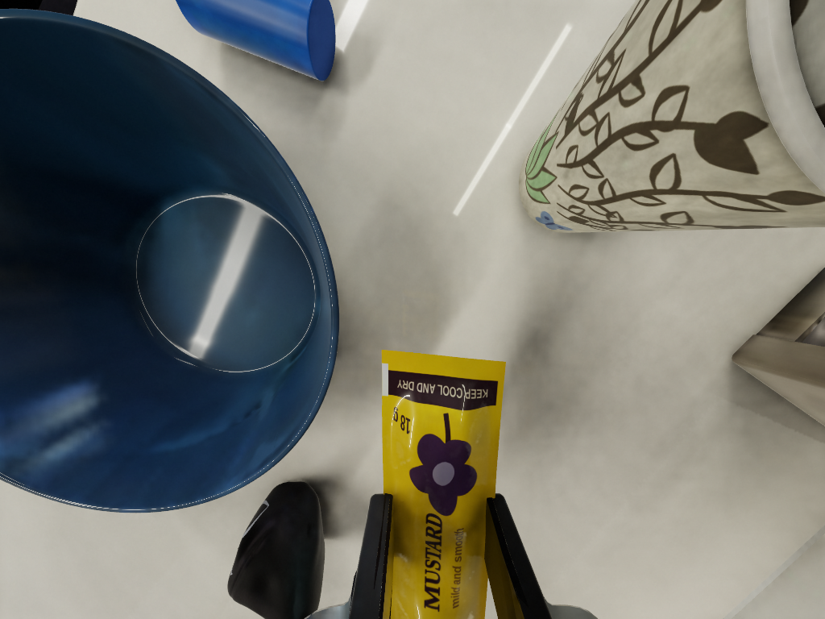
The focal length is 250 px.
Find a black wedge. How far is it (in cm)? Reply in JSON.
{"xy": [286, 520], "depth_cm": 14.6}
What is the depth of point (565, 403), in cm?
16.9
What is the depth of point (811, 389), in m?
0.135
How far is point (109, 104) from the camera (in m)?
0.096
